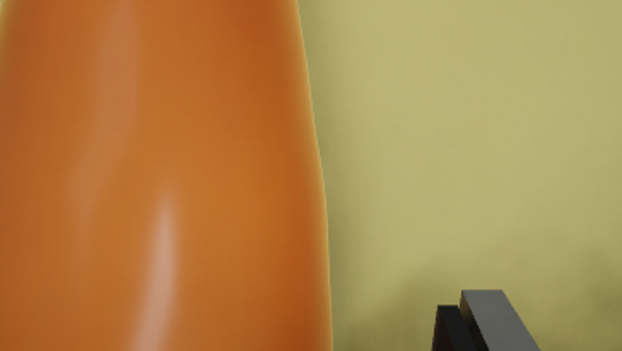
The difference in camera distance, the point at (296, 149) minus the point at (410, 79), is -30 mm.
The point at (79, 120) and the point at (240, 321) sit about 25 mm from each other.
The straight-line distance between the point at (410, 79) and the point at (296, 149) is 36 mm.
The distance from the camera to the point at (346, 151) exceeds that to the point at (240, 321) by 40 mm.
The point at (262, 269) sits 73 mm from the camera.
